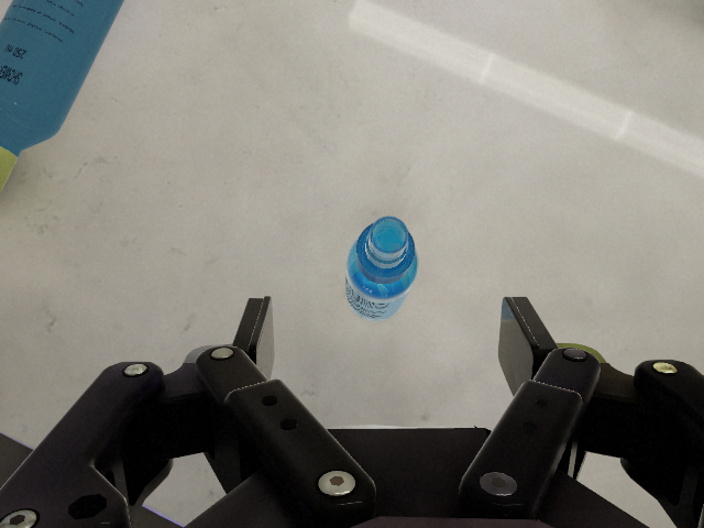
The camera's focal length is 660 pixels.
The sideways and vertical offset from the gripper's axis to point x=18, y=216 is 0.192 metres to the left and 0.013 metres down.
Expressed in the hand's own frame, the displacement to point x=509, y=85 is 0.079 metres to the right, 0.052 metres up and 0.198 metres forward.
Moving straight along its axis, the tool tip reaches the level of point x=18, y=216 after 0.156 metres.
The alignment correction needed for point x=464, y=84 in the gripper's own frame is 0.053 metres to the right and 0.052 metres up.
